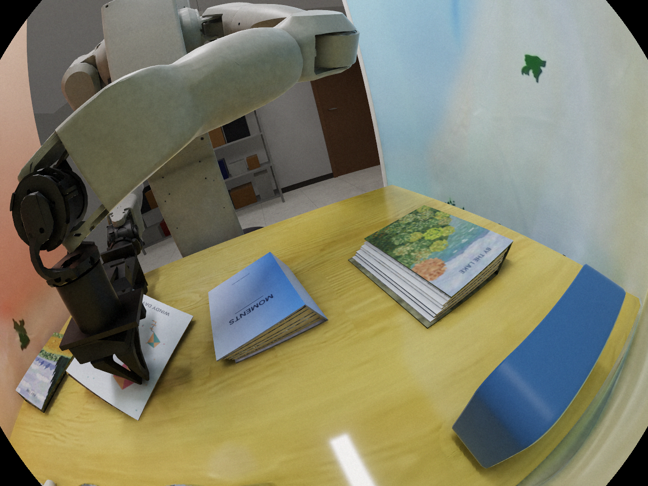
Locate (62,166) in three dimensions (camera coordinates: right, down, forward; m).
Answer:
(-0.246, -0.071, 0.142)

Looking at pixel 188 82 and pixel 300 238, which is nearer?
pixel 188 82

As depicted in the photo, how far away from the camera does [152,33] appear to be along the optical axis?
0.34 meters

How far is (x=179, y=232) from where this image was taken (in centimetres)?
59.0

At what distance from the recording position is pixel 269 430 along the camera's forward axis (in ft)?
0.59

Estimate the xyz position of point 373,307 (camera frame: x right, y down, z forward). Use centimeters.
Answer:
(5.8, 7.6, 29.2)

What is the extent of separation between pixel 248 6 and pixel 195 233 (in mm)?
578

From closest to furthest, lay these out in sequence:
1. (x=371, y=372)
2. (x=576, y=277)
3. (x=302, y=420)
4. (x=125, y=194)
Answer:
(x=576, y=277) → (x=125, y=194) → (x=302, y=420) → (x=371, y=372)

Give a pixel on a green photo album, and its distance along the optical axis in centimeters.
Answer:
(433, 274), 27.4 centimeters

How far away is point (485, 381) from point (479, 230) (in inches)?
10.61

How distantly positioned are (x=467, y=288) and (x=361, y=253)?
168mm

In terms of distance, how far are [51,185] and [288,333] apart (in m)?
0.28

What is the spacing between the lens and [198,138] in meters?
0.50

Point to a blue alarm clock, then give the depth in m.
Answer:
[549, 349], 0.085 m

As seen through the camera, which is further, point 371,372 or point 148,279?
point 148,279

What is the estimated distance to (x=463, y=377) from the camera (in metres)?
0.18

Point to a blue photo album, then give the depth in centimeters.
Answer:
(276, 305), 28.3 centimeters

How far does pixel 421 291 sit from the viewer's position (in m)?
0.27

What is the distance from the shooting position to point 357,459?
14.5cm

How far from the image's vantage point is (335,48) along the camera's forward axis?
11.86 inches
